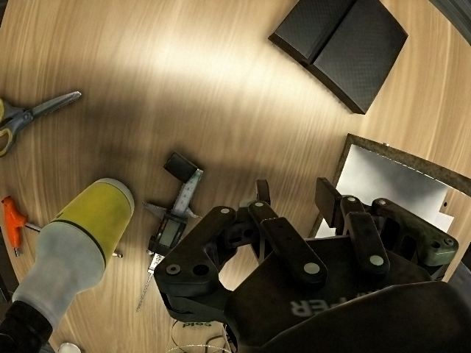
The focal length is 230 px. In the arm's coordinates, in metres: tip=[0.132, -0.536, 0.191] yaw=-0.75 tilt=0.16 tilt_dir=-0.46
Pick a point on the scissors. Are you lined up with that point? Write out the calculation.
Scissors: pixel (48, 107)
Going straight down, the gripper lands at: (258, 153)
Gap right in the picture ≈ -0.259 m
Gap up in the picture ≈ 0.086 m
Picture right, in the arm's axes = (cos(yaw), sin(yaw)) = (cos(-0.75), sin(-0.75)) = (0.732, -0.682)
Picture up, in the arm's axes = (-sin(yaw), cos(yaw)) = (0.682, 0.732)
Move = gap right × picture right + gap up × picture up = -0.259 × (0.732, -0.682) + 0.086 × (0.682, 0.732) = (-0.131, 0.240) m
Goal = tip + move = (0.132, -0.536) + (-0.131, 0.240) = (0.001, -0.296) m
Distance to move = √((-0.131)² + 0.240²) = 0.273 m
Lined up (within 0.02 m)? 0.273 ≥ 0.02, so no
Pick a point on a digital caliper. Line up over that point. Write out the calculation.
Digital caliper: pixel (170, 237)
Going straight down, the gripper lands at: (258, 153)
Gap right in the picture ≈ -0.116 m
Gap up in the picture ≈ -0.096 m
Picture right, in the arm's axes = (cos(yaw), sin(yaw)) = (cos(-0.75), sin(-0.75)) = (0.732, -0.682)
Picture up, in the arm's axes = (-sin(yaw), cos(yaw)) = (0.682, 0.732)
Move = gap right × picture right + gap up × picture up = -0.116 × (0.732, -0.682) + (-0.096) × (0.682, 0.732) = (-0.150, 0.009) m
Goal = tip + move = (0.132, -0.536) + (-0.150, 0.009) = (-0.018, -0.527) m
Distance to move = √((-0.150)² + 0.009²) = 0.150 m
Lined up before moving (within 0.02 m)? 0.150 ≥ 0.02, so no
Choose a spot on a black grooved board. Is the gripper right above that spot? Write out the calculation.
Black grooved board: pixel (345, 31)
Going straight down, the gripper lands at: (258, 153)
Gap right in the picture ≈ 0.105 m
Gap up in the picture ≈ 0.151 m
Picture right, in the arm's axes = (cos(yaw), sin(yaw)) = (cos(-0.75), sin(-0.75)) = (0.732, -0.682)
Picture up, in the arm's axes = (-sin(yaw), cos(yaw)) = (0.682, 0.732)
Move = gap right × picture right + gap up × picture up = 0.105 × (0.732, -0.682) + 0.151 × (0.682, 0.732) = (0.180, 0.039) m
Goal = tip + move = (0.132, -0.536) + (0.180, 0.039) = (0.312, -0.497) m
Distance to move = √(0.180² + 0.039²) = 0.184 m
Lined up (within 0.02 m)? 0.184 ≥ 0.02, so no
